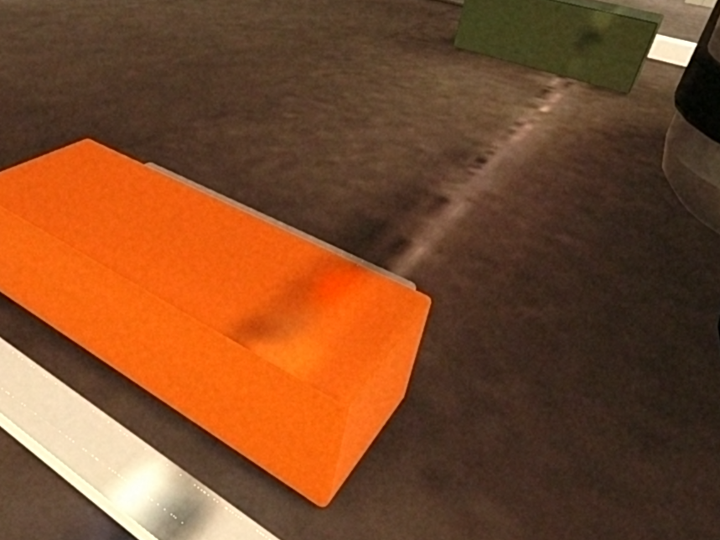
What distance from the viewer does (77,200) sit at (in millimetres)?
317

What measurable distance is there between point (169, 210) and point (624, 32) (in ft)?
2.234

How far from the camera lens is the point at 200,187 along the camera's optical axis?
0.367 meters

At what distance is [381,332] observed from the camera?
10.87 inches

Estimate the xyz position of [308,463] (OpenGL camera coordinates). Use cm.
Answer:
(-2.3, -8.2, -27.1)

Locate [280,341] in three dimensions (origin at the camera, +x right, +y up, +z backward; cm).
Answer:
(-3.4, -3.0, -26.1)

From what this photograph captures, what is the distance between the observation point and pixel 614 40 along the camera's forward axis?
0.798m

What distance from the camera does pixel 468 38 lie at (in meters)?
0.878

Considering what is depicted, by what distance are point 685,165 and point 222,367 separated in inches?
9.85

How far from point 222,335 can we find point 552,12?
28.58 inches

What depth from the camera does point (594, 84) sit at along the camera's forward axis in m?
0.833

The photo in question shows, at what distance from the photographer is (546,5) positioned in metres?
0.812

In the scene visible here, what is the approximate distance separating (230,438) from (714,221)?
0.258m

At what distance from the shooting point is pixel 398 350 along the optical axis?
282 millimetres

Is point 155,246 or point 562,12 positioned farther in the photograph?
point 562,12

